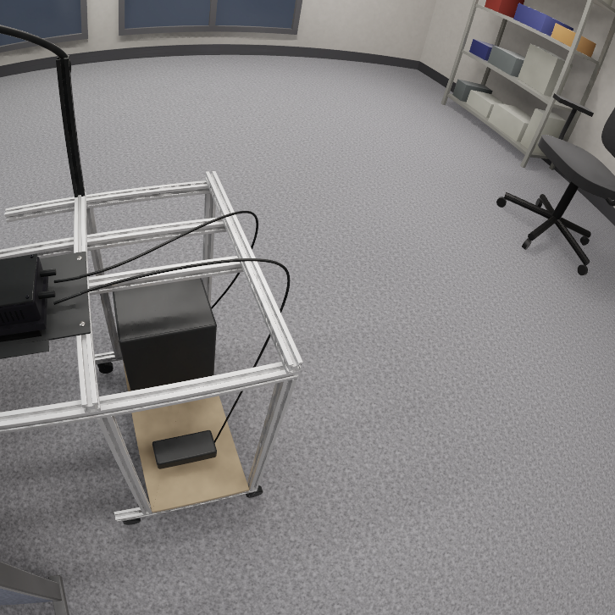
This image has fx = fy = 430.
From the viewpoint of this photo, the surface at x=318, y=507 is 0.993 meters away.
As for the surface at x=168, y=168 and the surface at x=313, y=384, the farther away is the surface at x=168, y=168.
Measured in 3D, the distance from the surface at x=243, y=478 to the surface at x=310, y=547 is 0.241 meters.
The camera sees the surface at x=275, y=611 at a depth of 0.801 meters.
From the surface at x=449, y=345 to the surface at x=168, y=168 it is 1.427 meters.
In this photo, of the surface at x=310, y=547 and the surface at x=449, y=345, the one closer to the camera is the surface at x=310, y=547.
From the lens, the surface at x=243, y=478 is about 0.921 meters away.
